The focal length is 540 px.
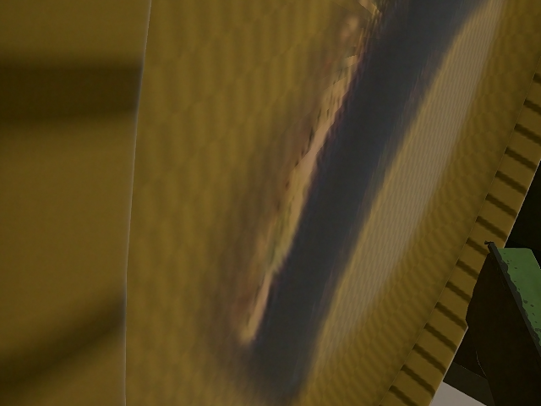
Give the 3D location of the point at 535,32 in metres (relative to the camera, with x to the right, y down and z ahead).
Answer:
(0.182, -0.117, 0.372)

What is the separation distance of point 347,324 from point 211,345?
5.70 inches

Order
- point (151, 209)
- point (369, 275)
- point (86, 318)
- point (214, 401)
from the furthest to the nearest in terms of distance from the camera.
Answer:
point (369, 275) > point (214, 401) > point (151, 209) > point (86, 318)

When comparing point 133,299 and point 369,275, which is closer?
point 133,299

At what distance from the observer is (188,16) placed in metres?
0.113

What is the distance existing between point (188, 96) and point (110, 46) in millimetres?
91

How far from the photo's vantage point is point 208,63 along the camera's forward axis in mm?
123

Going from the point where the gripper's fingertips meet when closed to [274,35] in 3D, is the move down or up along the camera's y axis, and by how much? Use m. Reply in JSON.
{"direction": "up", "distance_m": 0.053}

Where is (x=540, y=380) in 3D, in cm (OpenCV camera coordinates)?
(4.5, 2.9, 8.9)

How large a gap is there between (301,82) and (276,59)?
0.018 m

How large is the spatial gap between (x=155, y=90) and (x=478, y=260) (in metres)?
0.316

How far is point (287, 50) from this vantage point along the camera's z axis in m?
0.150

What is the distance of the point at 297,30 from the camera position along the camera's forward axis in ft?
0.493

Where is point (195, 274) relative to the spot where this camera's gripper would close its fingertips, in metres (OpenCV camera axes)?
(-0.024, 0.011, 0.021)

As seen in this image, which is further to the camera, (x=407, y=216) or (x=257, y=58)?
(x=407, y=216)

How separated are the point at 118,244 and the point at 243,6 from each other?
0.100 meters

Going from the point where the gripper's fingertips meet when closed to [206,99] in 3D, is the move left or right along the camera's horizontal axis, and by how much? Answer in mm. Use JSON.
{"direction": "left", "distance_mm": 18}

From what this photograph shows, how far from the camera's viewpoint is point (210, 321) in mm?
167

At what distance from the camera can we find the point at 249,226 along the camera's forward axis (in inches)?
6.57

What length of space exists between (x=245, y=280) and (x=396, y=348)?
200 mm

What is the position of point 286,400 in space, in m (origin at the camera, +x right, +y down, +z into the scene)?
(0.007, 0.093, 0.256)

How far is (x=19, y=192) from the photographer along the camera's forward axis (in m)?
0.031

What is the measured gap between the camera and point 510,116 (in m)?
0.390

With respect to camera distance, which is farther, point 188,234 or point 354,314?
point 354,314

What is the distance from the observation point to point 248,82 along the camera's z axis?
0.139 meters

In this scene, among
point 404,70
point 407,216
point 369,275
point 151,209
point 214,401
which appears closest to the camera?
point 151,209

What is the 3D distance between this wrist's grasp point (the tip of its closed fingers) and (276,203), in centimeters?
4.9
